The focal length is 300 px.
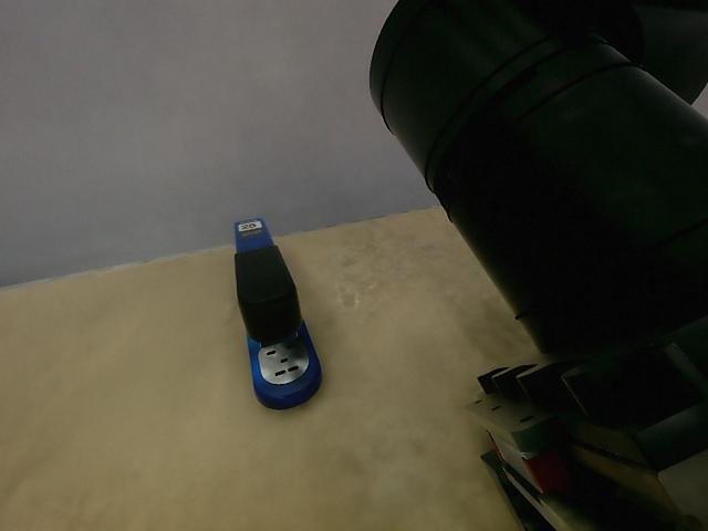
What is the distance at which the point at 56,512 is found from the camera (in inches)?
4.55

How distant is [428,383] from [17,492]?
180 millimetres

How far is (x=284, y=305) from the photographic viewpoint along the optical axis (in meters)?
0.124

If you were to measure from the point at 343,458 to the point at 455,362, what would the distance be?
3.02 inches

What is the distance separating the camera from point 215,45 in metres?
0.252

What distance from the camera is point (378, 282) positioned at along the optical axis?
0.228 meters

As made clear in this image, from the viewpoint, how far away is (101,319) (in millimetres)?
205

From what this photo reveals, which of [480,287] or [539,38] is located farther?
[480,287]

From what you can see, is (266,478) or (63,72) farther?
(63,72)

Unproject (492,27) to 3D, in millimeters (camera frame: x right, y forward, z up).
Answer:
(34, 75, 59)

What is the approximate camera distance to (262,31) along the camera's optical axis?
257 millimetres

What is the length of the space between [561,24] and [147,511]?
202mm

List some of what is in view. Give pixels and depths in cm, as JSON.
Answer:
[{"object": "blue stapler", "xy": [292, 376], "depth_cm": 14.9}]

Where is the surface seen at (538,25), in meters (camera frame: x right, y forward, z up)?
(0.044, 0.072, 0.057)

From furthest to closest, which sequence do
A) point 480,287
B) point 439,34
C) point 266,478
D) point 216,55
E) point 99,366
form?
point 216,55 → point 480,287 → point 99,366 → point 266,478 → point 439,34

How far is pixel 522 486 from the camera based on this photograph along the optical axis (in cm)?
6.0

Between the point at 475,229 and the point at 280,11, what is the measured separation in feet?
0.929

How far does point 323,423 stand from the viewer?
141mm
